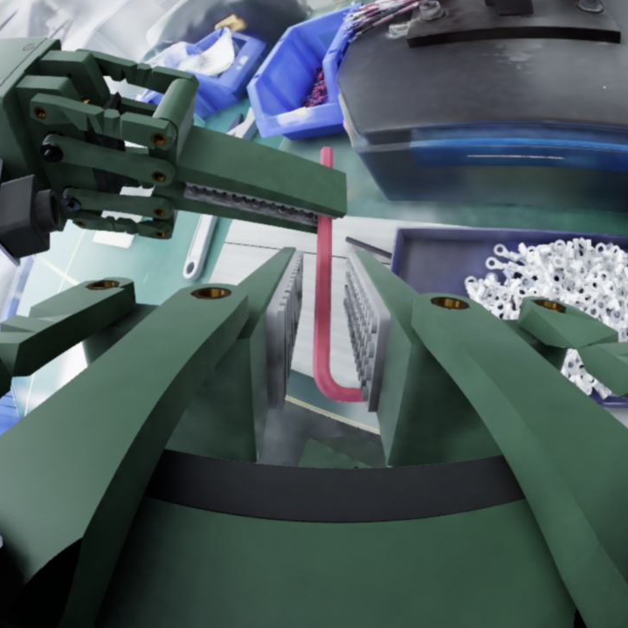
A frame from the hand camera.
[INFO] measured depth of the black plate seen at column 512, row 17 (inches): 5.9
[INFO] the surface at column 322, row 323 depth from viewpoint (inches): 4.8
[INFO] distance from camera to the press machine seen at column 547, row 98 (inches): 5.4
[INFO] the surface at column 436, row 24 depth (inches): 7.4
[INFO] range to the surface at column 452, row 253 (inches): 7.8
[INFO] depth order the surface at column 398, row 8 vs the surface at column 31, row 186 - farther: surface at column 398, row 8
[INFO] the red hex key seen at column 318, row 370 depth from viewpoint (inches): 4.6
[INFO] the red hex key seen at column 318, row 370 → the black plate seen at column 512, row 17 length (inches): 11.9
